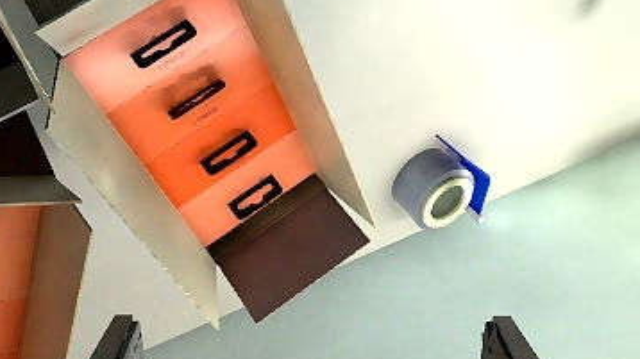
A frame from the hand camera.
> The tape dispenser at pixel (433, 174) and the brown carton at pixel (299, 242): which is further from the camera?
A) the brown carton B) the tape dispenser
B
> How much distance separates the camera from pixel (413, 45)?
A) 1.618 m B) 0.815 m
B
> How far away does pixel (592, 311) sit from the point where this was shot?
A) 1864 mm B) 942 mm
B
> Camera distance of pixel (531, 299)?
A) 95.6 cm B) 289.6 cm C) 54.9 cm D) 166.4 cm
A
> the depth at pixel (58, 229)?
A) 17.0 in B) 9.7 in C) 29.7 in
A
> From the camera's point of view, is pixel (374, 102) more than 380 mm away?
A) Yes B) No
A
